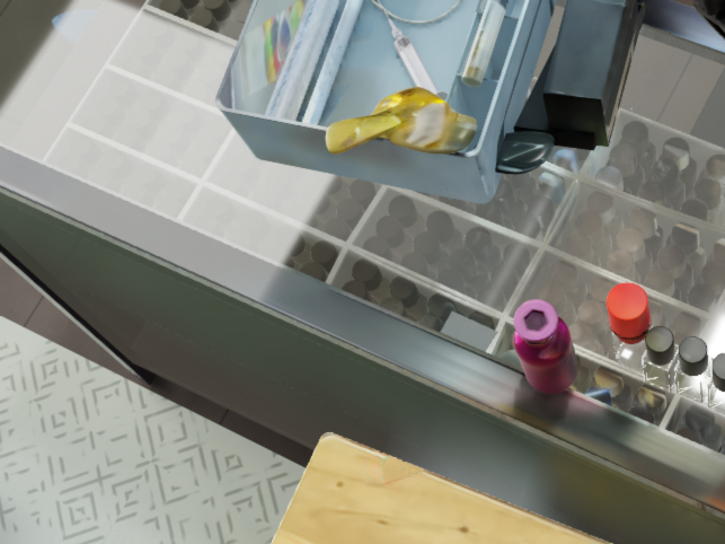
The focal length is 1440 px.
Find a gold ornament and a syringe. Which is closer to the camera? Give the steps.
Gold ornament: pixel (421, 122), depth ≈ 122.2 cm
Syringe: pixel (423, 75), depth ≈ 134.9 cm
Compare the depths: 122.2 < 134.9
Answer: gold ornament
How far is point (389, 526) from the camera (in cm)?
127.5
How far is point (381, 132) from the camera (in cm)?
123.2
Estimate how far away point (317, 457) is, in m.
1.312
